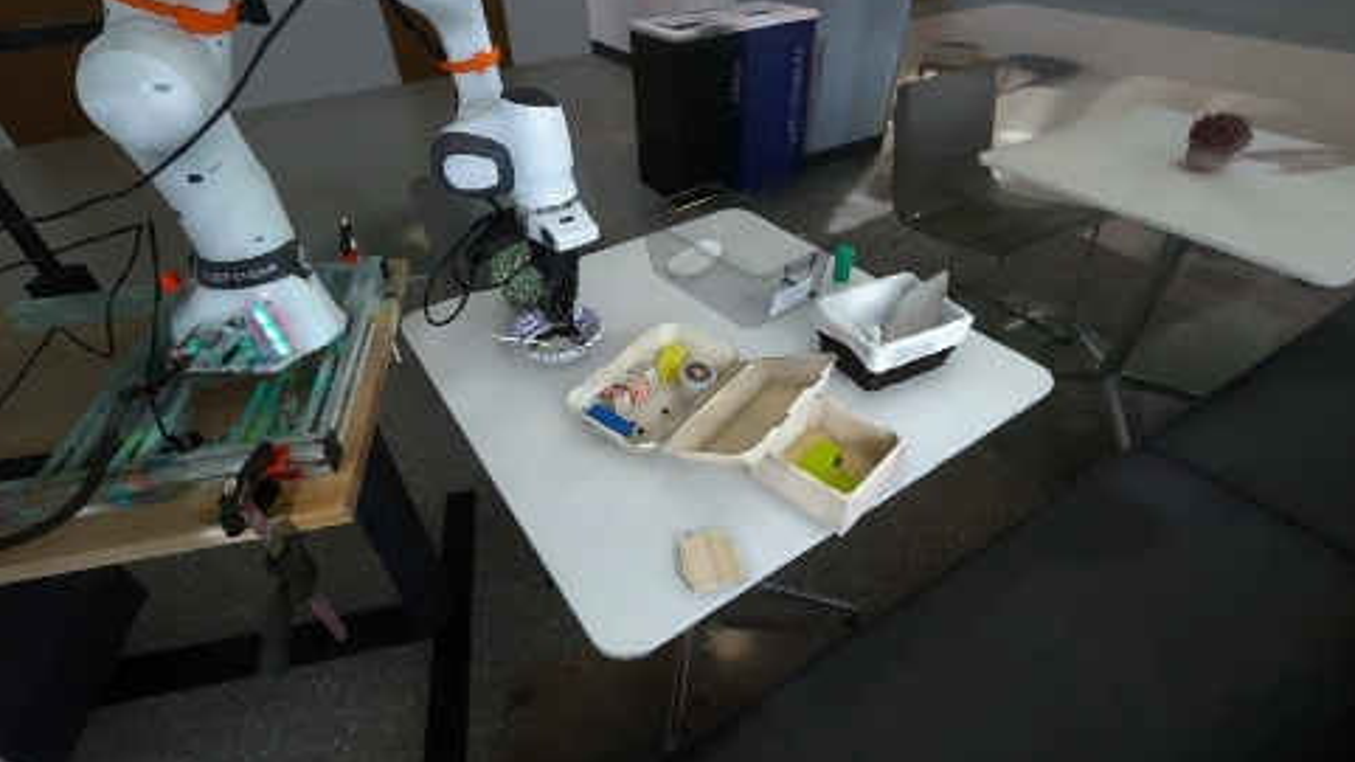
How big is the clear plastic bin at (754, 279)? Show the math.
Real size ≈ 35.5 cm
Opposite edges: (632, 211), (817, 293)
Apparent size = √((817 − 632)² + (293 − 211)²) = 202 px
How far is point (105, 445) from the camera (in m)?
0.671
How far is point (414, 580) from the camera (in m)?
1.228
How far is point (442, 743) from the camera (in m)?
1.166
